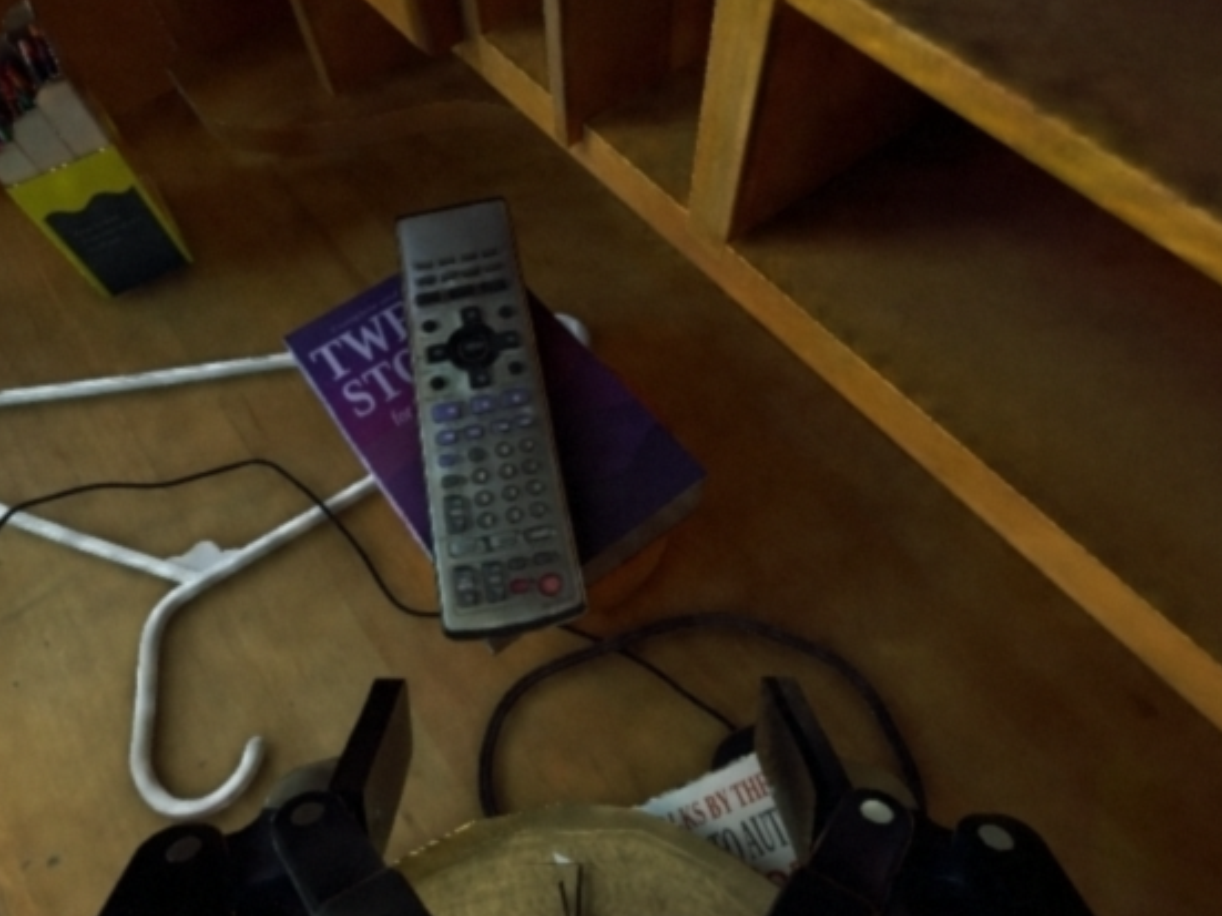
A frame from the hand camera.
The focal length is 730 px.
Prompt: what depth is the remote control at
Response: Around 286 mm.

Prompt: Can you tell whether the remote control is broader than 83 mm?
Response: No.

